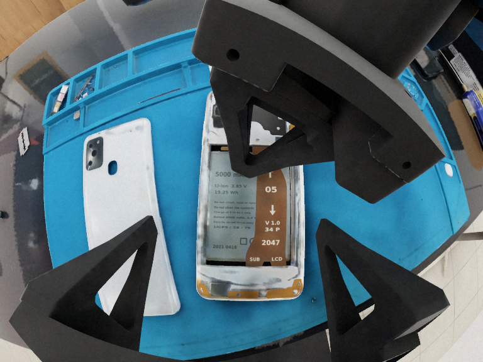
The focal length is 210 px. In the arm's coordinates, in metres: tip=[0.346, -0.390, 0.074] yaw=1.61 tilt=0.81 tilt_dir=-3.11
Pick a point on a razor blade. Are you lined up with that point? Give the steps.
Razor blade: at (26, 140)
Where the gripper would land if it went straight down: (236, 227)
Error right in the image ≈ -0.268 m
Error up in the image ≈ 0.083 m
Image right, in the arm's axes = (cos(yaw), sin(yaw)) = (cos(1.61), sin(1.61)) = (-0.039, 0.999)
Image up, in the arm's axes = (-sin(yaw), cos(yaw)) = (-0.999, -0.039)
Move = error right × image right + error up × image up = -0.268 × (-0.039, 0.999) + 0.083 × (-0.999, -0.039) = (-0.072, -0.271) m
Target = tip + move = (0.346, -0.390) + (-0.072, -0.271) = (0.274, -0.661) m
Distance to move = √((-0.072)² + (-0.271)²) = 0.280 m
Lined up (within 0.02 m)? 0.280 ≥ 0.02, so no
